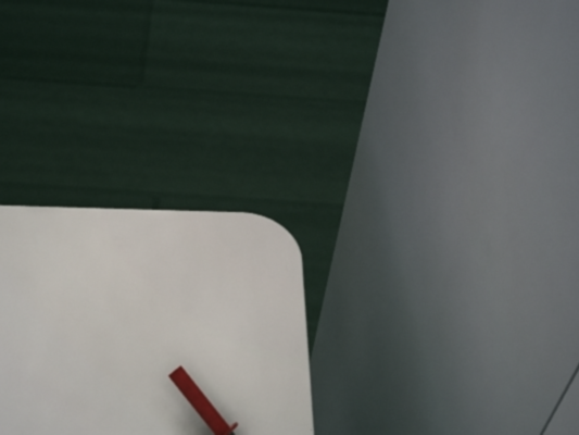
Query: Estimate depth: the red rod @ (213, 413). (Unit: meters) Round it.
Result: 0.8
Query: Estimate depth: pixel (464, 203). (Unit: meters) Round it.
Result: 0.8
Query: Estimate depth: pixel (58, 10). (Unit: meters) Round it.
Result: 2.1
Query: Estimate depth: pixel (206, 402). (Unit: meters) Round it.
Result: 0.8
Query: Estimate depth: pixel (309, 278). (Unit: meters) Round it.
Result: 1.8
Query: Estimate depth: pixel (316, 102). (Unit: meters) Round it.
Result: 2.1
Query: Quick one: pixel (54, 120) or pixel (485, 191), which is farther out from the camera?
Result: pixel (54, 120)
